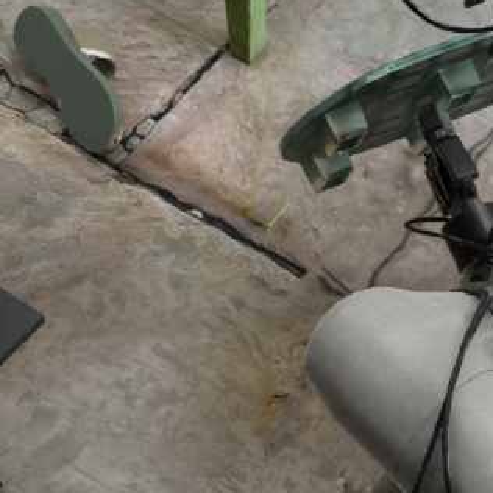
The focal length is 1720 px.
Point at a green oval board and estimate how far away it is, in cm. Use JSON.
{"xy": [342, 117], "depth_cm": 179.4}
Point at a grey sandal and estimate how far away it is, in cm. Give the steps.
Pixel: (78, 77)
Endpoints: (53, 90), (113, 51)
Span in pixels = sqrt((113 - 53)^2 + (90 - 51)^2) = 72 px
True span ≈ 9.2 cm
Distance = focal length * true span / span in pixels = 1720 * 9.2 / 72 = 219.8 cm
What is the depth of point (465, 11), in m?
2.473
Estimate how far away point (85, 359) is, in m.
2.024
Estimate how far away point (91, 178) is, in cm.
220.0
